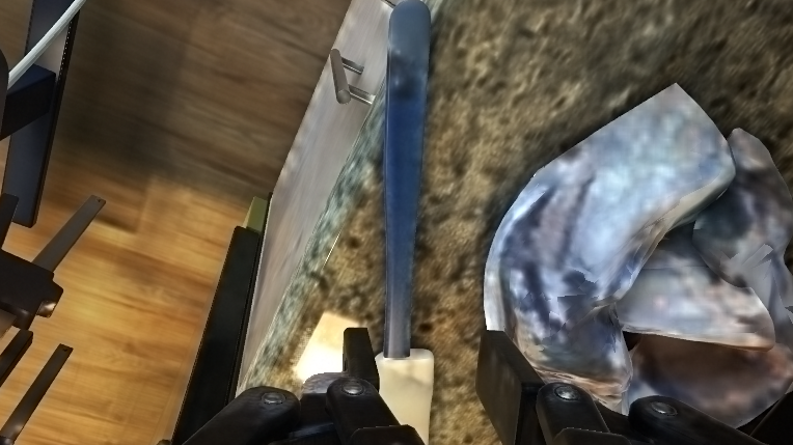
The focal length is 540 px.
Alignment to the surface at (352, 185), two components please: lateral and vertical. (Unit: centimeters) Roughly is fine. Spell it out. left two centimetres and up four centimetres
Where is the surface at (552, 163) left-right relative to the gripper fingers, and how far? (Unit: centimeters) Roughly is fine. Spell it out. right seven centimetres
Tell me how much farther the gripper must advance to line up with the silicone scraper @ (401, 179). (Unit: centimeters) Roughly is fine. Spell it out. nine centimetres
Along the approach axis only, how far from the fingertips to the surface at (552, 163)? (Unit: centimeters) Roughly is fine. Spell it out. eight centimetres
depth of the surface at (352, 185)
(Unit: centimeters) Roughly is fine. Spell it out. twenty-five centimetres
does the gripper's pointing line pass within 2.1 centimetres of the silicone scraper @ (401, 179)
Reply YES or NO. NO
